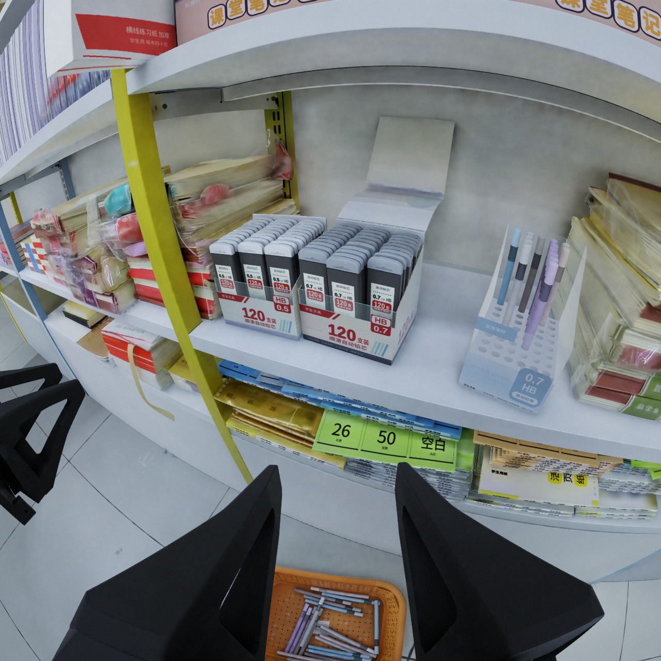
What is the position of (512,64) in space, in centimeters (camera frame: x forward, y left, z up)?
(16.8, -14.6, 21.3)

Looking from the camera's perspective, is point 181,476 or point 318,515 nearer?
point 318,515

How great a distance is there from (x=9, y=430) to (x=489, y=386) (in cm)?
37.9

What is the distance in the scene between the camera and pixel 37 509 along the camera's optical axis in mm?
650

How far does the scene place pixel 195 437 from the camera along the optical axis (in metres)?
0.659

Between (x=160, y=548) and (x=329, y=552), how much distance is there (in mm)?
455

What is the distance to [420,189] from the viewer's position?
0.391 meters

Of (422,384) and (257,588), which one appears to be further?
(422,384)

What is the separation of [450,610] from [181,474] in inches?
38.45

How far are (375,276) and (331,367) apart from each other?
0.107 metres

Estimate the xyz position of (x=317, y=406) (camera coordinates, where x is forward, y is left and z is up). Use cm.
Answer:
(45.2, 1.9, -10.8)

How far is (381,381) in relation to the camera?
1.050ft

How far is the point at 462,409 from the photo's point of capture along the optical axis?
28.5cm

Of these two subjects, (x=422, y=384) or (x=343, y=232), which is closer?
(x=422, y=384)

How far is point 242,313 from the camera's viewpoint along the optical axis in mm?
385

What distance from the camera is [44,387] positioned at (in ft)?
0.596

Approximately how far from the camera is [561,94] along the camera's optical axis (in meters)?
0.200
